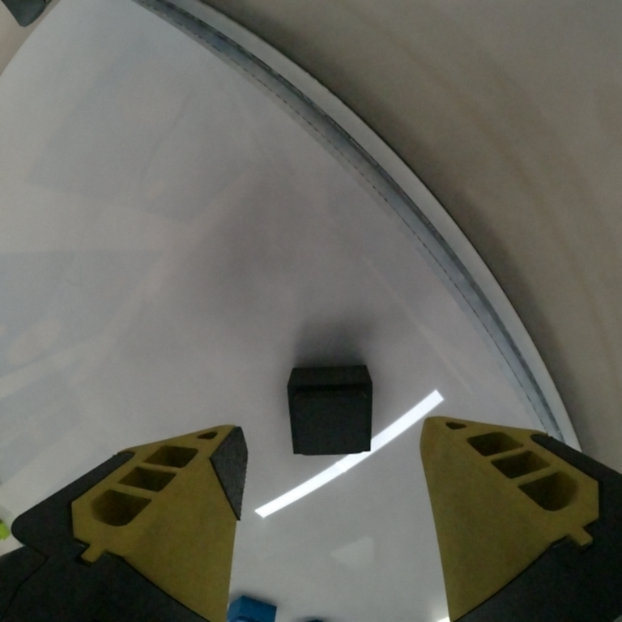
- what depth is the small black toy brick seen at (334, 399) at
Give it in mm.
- About 106 mm
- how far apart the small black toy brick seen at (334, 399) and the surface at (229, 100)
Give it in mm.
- About 133 mm
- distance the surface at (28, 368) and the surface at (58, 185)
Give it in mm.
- About 121 mm
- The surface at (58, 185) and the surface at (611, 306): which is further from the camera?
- The surface at (58, 185)
